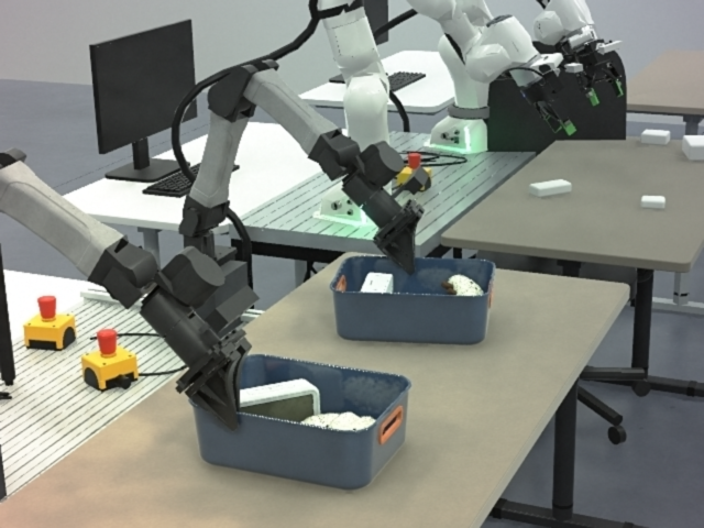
What's the depth of the blue basket at (366, 317) in this frame?
[1] 0.37 m
[2] 2.20 m
[3] 0.67 m
[4] 1.21 m
2
Say whether pixel (217, 151) sits closer to the lens than pixel (453, 28) does.
[1] Yes
[2] No
1
Between pixel (17, 452) and the blue basket at (366, 317), how far is it?
[1] 0.15 m
[2] 0.24 m
[3] 0.39 m
[4] 0.63 m
4
From this vantage point, how far off is pixel (99, 387)?
[1] 3.92 m
[2] 2.36 m
2
Find the distance between pixel (582, 450) and the camera.
[1] 2.42 m
[2] 1.55 m
[3] 3.78 m
3
What is the depth value of pixel (59, 413)?
[1] 2.28 m
[2] 1.23 m
1
Pixel (17, 452) is how far from the camera?
[1] 8.88 m
[2] 2.14 m
[3] 1.05 m
[4] 4.36 m
2
